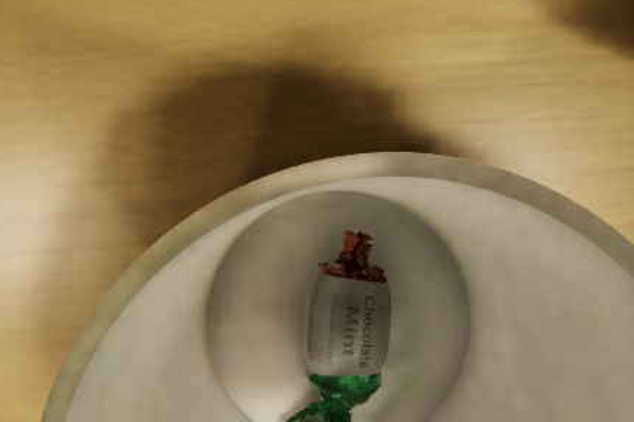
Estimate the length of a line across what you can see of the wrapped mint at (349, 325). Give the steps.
Physical size: about 1.9 cm
Opposite edges: (303, 325), (391, 325)
Size in pixels = 391 - 303 = 88 px
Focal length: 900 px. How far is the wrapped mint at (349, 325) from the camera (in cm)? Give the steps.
Depth = focal length * physical size / size in pixels = 900 * 1.9 / 88 = 19.4 cm
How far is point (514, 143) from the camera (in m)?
0.212
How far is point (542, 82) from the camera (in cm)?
21.1
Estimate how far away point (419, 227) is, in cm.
20.7
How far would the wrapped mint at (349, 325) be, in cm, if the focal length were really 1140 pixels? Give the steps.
Depth = focal length * physical size / size in pixels = 1140 * 1.9 / 88 = 24.6 cm
